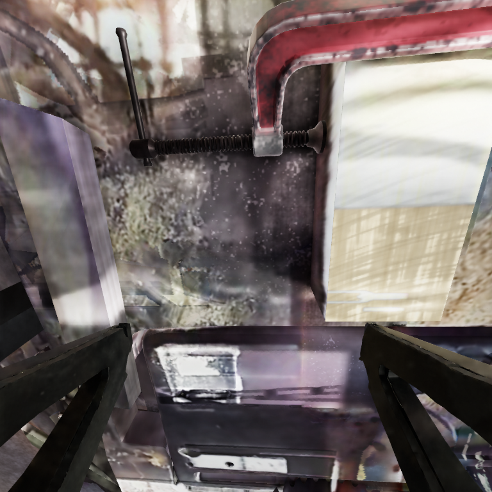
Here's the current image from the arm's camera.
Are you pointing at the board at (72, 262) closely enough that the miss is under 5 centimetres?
Nope.
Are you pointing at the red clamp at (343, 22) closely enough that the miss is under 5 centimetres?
Nope.
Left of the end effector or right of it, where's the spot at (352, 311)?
right
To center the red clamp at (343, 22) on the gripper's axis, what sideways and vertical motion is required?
Right 3.5 centimetres, up 10.6 centimetres.
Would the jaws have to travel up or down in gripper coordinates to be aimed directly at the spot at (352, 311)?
Down.
